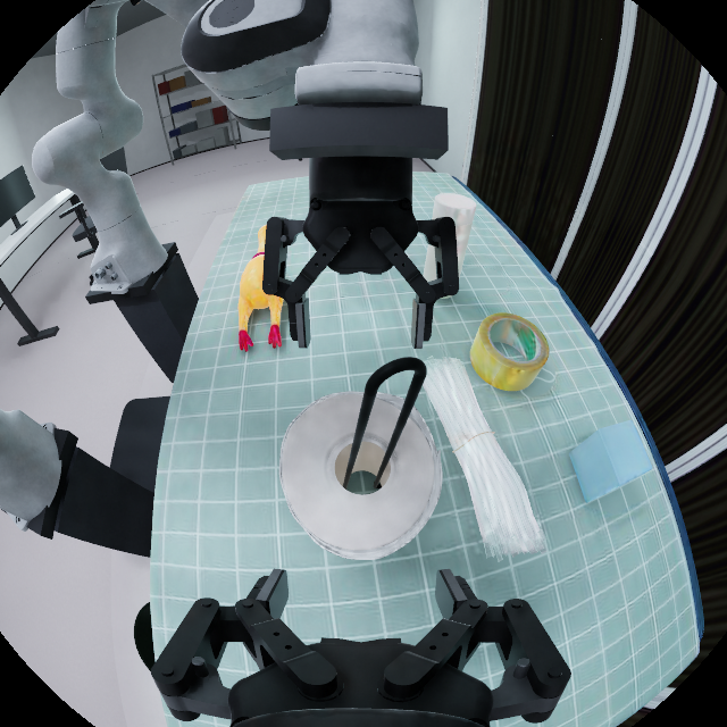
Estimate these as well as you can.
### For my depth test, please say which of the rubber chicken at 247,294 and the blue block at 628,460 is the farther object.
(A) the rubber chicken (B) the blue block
A

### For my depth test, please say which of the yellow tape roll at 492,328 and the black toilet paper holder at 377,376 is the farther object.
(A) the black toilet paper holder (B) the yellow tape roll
B

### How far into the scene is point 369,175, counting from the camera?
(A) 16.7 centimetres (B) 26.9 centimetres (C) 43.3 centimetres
A

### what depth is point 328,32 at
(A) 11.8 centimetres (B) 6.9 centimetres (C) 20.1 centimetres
A

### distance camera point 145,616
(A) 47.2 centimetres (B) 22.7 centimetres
A

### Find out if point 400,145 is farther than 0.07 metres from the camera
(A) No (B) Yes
B

